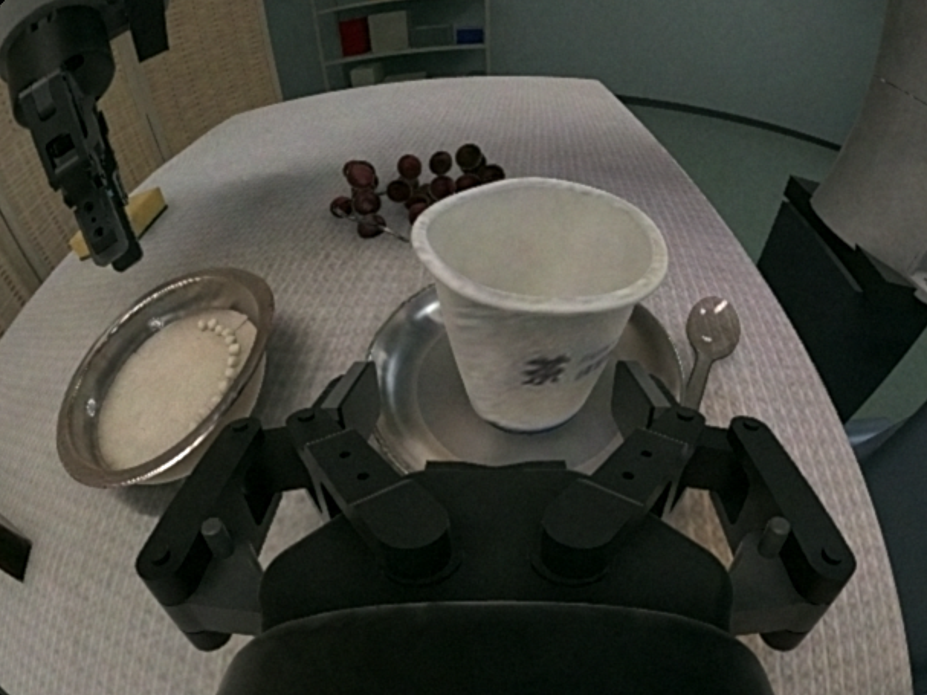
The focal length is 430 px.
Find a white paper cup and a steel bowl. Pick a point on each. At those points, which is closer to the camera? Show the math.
White paper cup: pixel (536, 336), depth ≈ 11.7 cm
Steel bowl: pixel (115, 336), depth ≈ 17.5 cm
Depths: 11.7 < 17.5
Closer: white paper cup
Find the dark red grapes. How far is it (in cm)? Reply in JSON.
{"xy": [362, 171], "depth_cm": 25.7}
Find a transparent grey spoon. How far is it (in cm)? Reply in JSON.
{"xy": [723, 336], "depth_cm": 20.5}
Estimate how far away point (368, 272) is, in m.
0.25
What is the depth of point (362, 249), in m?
0.26
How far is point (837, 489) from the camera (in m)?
0.15
